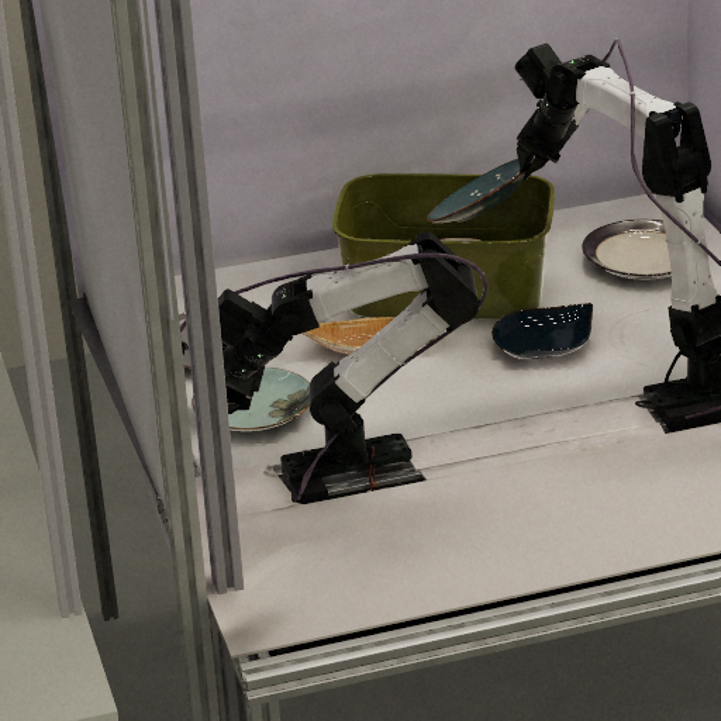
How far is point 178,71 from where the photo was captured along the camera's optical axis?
286.7 cm

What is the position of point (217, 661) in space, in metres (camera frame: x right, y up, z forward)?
(-0.230, -0.484, 3.602)

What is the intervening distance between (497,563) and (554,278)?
922 millimetres

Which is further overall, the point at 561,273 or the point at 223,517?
the point at 561,273

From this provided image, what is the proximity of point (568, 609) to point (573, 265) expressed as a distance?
3.500 ft

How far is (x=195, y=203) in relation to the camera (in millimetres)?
2959

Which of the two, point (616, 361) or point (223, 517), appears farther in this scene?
point (616, 361)

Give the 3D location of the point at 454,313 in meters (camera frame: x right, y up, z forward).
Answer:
(0.140, 0.071, 3.357)

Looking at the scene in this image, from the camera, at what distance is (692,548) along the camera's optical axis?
329.0cm

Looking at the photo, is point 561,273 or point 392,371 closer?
point 392,371

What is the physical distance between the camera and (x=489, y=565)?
10.748ft

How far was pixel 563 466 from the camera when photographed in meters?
3.50

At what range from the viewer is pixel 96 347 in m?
3.97

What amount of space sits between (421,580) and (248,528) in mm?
300

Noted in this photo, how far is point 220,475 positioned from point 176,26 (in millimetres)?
672

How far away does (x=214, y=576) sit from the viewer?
3.24m

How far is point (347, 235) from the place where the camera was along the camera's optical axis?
12.719ft
